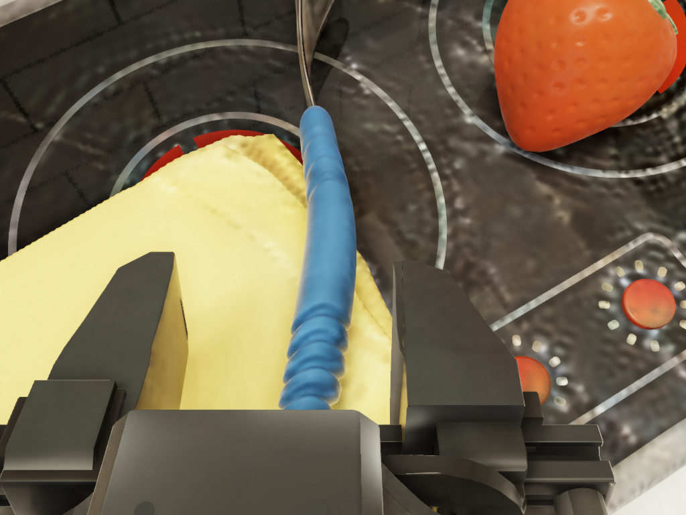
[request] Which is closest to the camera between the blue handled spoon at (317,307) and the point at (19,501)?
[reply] The point at (19,501).
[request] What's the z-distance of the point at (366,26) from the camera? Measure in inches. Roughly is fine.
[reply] Roughly 8 inches.
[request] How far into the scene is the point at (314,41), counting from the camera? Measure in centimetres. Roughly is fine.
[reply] Roughly 21 centimetres.
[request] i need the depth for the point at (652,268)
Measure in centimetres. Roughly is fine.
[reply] Roughly 19 centimetres.
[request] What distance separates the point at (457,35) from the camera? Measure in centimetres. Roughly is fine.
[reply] Roughly 21 centimetres.
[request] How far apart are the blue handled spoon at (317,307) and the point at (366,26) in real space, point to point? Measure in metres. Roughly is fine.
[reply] Roughly 0.09 metres.
